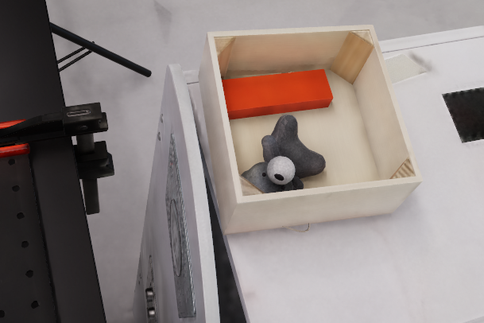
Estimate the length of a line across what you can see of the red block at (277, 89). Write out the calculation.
Real size ~ 3.1 cm
Edges: (275, 74), (280, 113)
Apparent size = sqrt((280 - 275)**2 + (113 - 74)**2) = 39 px
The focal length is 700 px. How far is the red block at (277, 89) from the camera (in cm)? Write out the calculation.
Distance from the camera = focal length * real size / apparent size = 700 * 3.1 / 39 = 55.6 cm
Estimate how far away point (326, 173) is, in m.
0.53
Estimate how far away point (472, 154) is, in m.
0.58
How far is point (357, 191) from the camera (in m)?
0.47
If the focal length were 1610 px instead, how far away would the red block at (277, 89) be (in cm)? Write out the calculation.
Distance from the camera = focal length * real size / apparent size = 1610 * 3.1 / 39 = 128.0 cm
